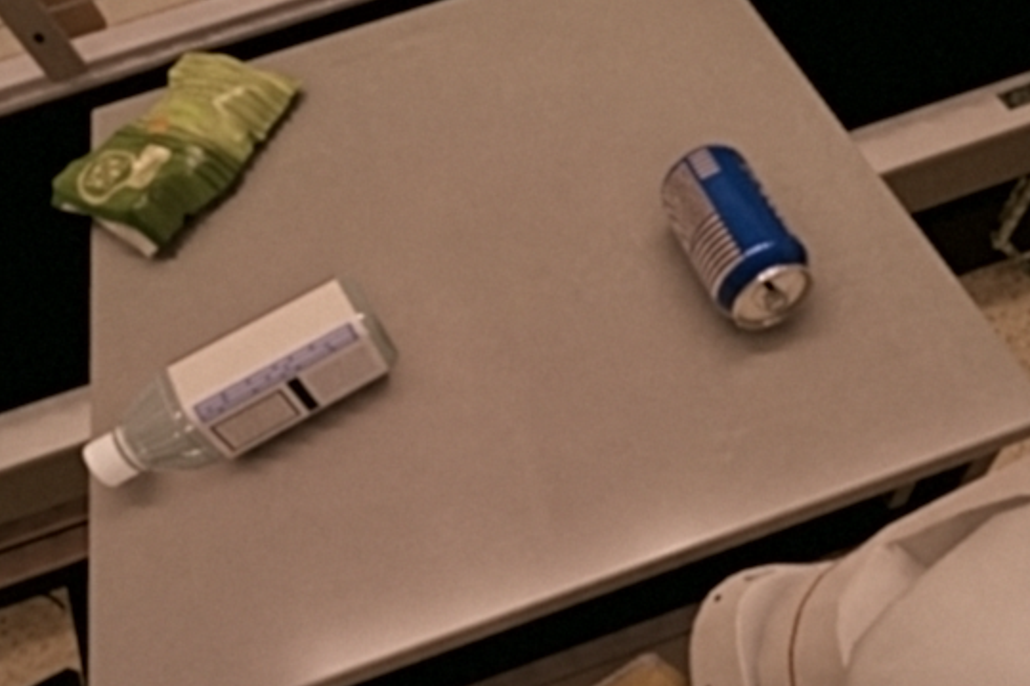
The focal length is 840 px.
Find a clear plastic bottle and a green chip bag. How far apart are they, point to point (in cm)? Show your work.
Clear plastic bottle: pixel (295, 377), depth ≈ 52.1 cm
Green chip bag: pixel (216, 132), depth ≈ 68.6 cm
Offset across the image ≈ 24.1 cm
Depth offset = 68.6 − 52.1 = 16.5 cm
Straight-line distance = √(offset across the image² + depth offset²) = √(24.1² + 16.5²) = 29.2 cm
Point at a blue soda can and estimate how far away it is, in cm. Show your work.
Position in the image: (734, 213)
Opposite edges: (680, 155), (788, 316)
Span in pixels = √((788 − 680)² + (316 − 155)²) = 194 px
True span ≈ 12.9 cm
Depth = focal length × true span / span in pixels = 840 × 12.9 / 194 = 55.9 cm
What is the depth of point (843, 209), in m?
0.60
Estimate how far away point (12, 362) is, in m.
1.10
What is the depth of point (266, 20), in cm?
83.9
